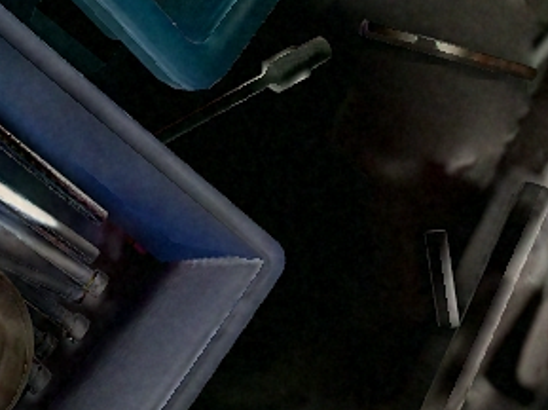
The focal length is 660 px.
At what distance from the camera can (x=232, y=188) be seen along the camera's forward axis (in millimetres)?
310

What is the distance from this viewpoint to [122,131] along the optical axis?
8.36 inches

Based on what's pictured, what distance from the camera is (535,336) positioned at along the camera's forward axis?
1.288ft

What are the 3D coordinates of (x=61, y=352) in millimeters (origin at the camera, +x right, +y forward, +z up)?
(-89, 272, -62)

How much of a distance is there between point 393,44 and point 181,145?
0.124 meters

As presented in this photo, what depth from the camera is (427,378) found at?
0.363 meters

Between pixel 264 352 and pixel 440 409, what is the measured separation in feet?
0.300

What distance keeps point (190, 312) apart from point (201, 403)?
0.255 feet

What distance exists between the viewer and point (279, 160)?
32.1cm

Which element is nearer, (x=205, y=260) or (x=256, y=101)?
(x=205, y=260)

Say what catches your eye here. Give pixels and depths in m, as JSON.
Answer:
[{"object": "long metal rod", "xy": [480, 314], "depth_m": 0.357}]

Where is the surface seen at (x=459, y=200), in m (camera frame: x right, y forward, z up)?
(0.093, 0.367, 0.004)

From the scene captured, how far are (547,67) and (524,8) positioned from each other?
1.35 inches

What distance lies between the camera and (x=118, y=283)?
282mm

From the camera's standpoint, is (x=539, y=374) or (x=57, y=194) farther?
(x=539, y=374)

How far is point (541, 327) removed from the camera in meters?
0.394

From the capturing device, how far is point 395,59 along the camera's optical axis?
0.347 meters
